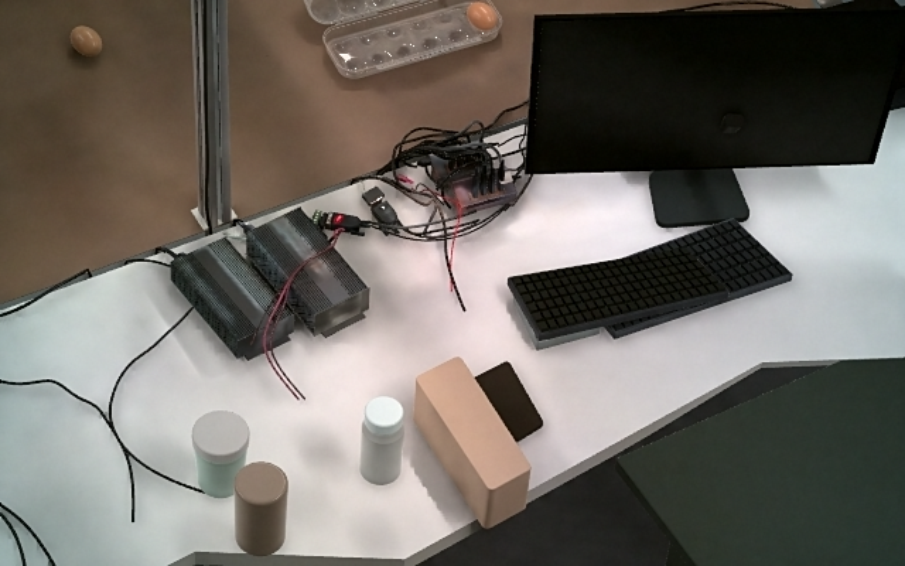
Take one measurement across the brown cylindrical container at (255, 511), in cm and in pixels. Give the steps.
Real size ≈ 7.3 cm
Edges: (234, 508), (287, 508)
Apparent size = 287 - 234 = 53 px
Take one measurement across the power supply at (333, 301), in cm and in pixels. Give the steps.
Real size ≈ 11.4 cm
Edges: (304, 266), (352, 324)
Apparent size = √((352 - 304)² + (324 - 266)²) = 75 px
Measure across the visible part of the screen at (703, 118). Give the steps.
Real size ≈ 55.5 cm
Edges: (527, 122), (889, 114)
Apparent size = √((889 - 527)² + (122 - 114)²) = 362 px
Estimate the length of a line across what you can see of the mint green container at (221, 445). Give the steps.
Real size ≈ 13.1 cm
Edges: (221, 410), (221, 497)
Apparent size = 497 - 410 = 87 px
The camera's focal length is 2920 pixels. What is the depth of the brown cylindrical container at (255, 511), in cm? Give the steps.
Distance = focal length · real size / apparent size = 2920 · 7.3 / 53 = 402.2 cm
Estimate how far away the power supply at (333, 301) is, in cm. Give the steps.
Distance = focal length · real size / apparent size = 2920 · 11.4 / 75 = 443.8 cm
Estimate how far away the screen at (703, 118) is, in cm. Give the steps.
Distance = focal length · real size / apparent size = 2920 · 55.5 / 362 = 447.7 cm
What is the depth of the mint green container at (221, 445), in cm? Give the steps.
Distance = focal length · real size / apparent size = 2920 · 13.1 / 87 = 439.7 cm
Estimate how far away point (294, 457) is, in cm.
426.0
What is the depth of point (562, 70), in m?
4.312
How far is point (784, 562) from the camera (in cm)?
419.0
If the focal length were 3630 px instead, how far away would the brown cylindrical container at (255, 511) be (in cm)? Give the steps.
Distance = focal length · real size / apparent size = 3630 · 7.3 / 53 = 500.0 cm
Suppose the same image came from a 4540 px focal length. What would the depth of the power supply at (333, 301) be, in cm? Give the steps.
Distance = focal length · real size / apparent size = 4540 · 11.4 / 75 = 690.1 cm
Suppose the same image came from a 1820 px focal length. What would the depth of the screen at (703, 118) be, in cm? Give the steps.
Distance = focal length · real size / apparent size = 1820 · 55.5 / 362 = 279.0 cm
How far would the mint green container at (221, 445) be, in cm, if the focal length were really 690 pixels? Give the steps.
Distance = focal length · real size / apparent size = 690 · 13.1 / 87 = 103.9 cm
